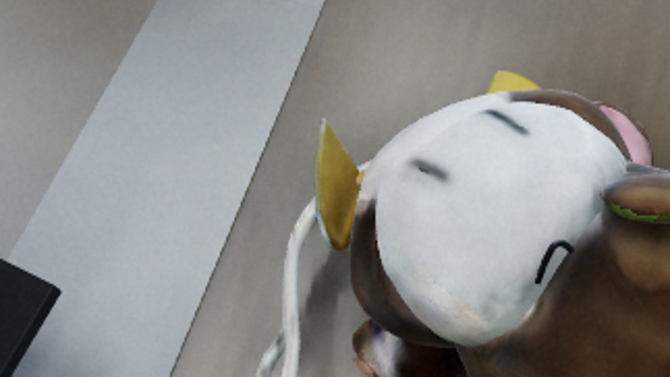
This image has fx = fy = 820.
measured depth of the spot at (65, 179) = 39.7 inches
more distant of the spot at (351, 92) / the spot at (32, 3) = the spot at (32, 3)
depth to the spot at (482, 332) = 3.6 inches
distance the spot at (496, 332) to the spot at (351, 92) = 2.4 inches
